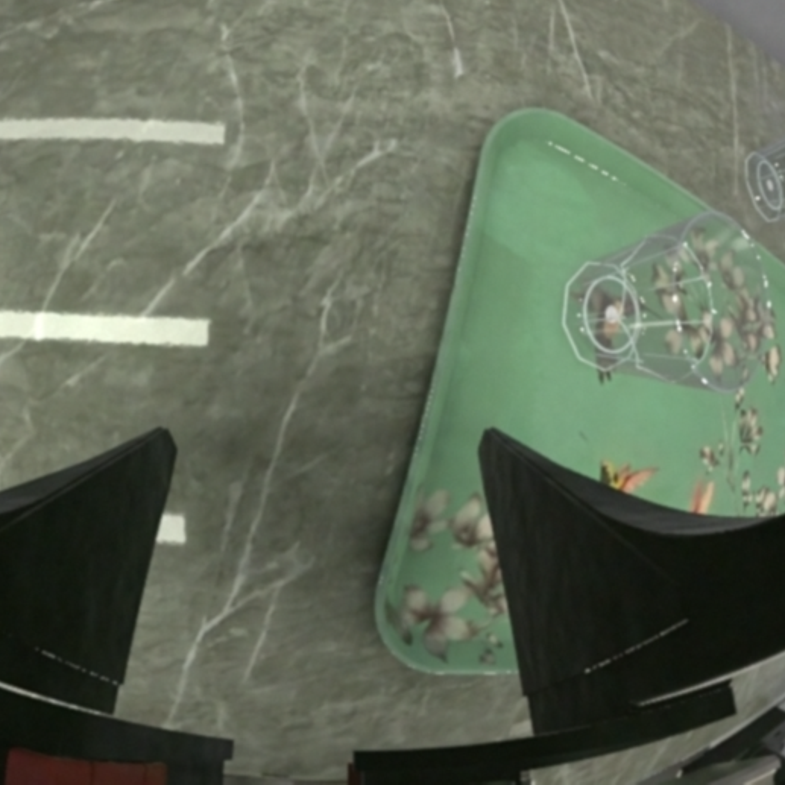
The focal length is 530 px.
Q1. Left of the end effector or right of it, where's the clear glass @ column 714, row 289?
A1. That's right.

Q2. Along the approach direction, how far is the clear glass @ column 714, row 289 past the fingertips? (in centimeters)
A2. Approximately 10.5 centimeters.

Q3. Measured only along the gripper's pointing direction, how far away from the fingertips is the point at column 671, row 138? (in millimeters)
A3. Close to 248 millimeters.

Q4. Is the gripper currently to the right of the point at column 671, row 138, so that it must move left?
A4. nope

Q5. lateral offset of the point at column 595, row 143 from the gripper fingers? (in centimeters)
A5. Probably 15.4 centimeters right.

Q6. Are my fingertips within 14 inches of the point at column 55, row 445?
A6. yep

